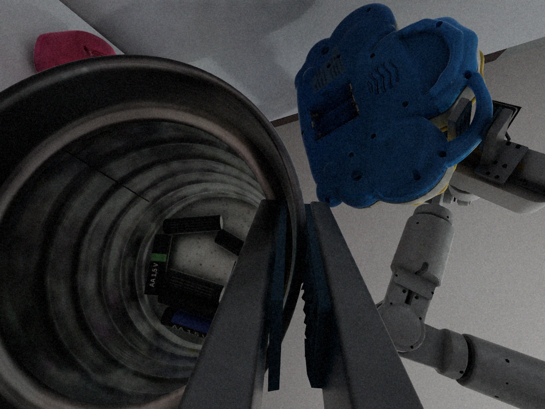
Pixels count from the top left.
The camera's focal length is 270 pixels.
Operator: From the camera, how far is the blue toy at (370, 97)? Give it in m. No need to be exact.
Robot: ~0.27 metres
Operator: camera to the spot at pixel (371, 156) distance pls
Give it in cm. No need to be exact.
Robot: ~26 centimetres
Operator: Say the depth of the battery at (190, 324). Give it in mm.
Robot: ~209 millimetres
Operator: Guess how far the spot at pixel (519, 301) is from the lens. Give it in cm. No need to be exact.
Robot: ~128 centimetres
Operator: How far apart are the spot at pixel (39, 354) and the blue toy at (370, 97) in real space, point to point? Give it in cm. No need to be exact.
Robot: ~30 centimetres
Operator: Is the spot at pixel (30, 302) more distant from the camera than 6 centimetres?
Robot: Yes
